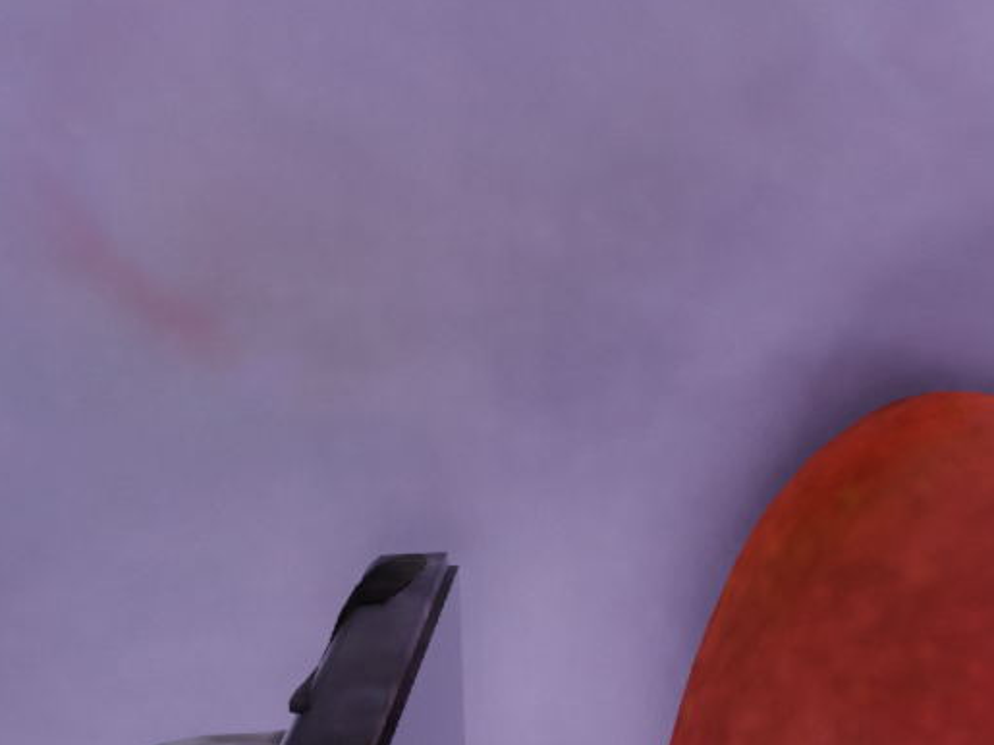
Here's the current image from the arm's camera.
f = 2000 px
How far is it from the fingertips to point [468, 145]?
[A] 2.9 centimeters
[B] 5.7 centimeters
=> B
